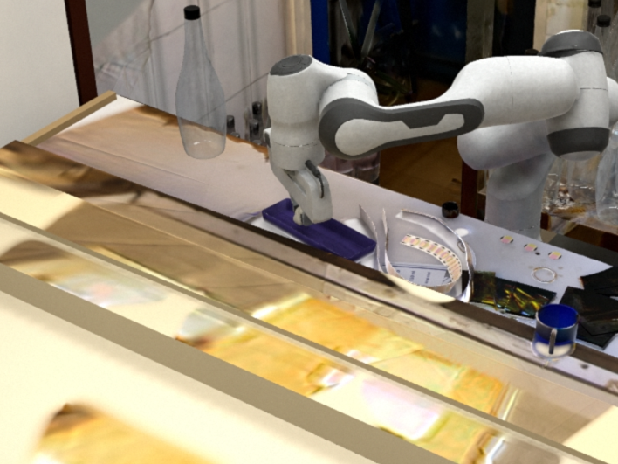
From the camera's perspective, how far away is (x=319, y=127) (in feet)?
6.70

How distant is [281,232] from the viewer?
2.27 metres

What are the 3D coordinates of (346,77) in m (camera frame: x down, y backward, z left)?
(-0.249, -2.099, -0.061)

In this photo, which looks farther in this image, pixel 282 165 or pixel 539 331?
pixel 282 165

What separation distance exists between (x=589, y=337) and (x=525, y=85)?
41.1 cm

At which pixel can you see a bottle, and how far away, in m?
(209, 126), 2.447 m

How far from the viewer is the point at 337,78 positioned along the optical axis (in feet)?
6.87

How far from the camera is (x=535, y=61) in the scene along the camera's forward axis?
6.863ft

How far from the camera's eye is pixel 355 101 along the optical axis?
6.634 ft

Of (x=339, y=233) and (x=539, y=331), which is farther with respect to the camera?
(x=339, y=233)

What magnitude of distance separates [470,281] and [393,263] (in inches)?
5.81

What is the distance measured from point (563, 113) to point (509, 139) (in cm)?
31.7

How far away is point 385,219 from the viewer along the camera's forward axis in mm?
2247

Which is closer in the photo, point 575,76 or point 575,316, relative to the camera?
point 575,316

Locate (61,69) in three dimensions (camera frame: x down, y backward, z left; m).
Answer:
(-0.328, -2.620, 0.500)

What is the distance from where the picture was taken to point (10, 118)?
2.54 meters

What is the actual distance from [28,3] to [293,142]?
0.70 m

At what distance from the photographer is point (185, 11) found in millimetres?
2359
